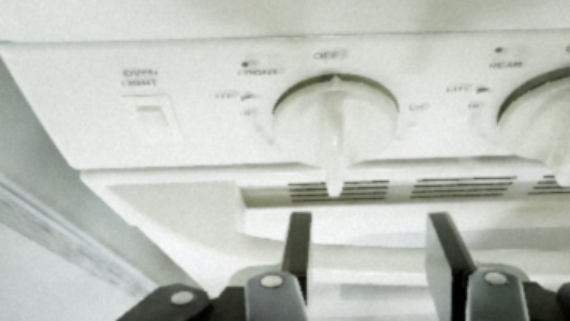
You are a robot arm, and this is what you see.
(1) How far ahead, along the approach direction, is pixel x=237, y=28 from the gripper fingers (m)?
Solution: 0.036 m
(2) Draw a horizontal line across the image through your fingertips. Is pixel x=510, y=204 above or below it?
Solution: above
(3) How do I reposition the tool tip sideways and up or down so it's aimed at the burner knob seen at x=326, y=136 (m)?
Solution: left 0.014 m; up 0.020 m
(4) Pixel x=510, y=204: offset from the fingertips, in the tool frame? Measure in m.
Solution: right 0.089 m; down 0.054 m; forward 0.149 m
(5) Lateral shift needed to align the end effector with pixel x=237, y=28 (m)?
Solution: left 0.043 m
